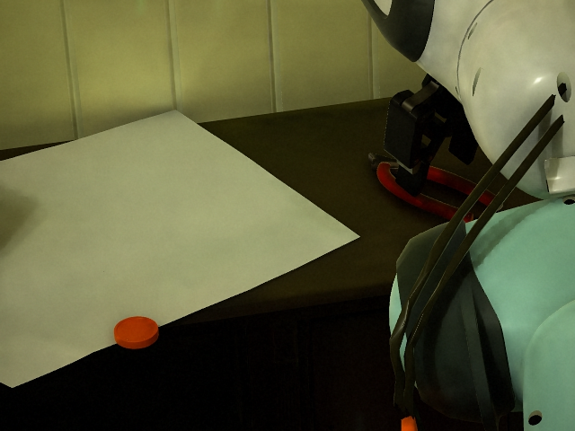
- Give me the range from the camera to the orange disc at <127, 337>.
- It's about 1.62 m away.
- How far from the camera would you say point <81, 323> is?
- Somewhere near 1.65 m.
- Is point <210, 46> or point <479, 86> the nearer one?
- That would be point <479, 86>.
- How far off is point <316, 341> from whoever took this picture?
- Roughly 1.70 m from the viewpoint.
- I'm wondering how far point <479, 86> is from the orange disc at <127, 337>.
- About 0.50 m apart.
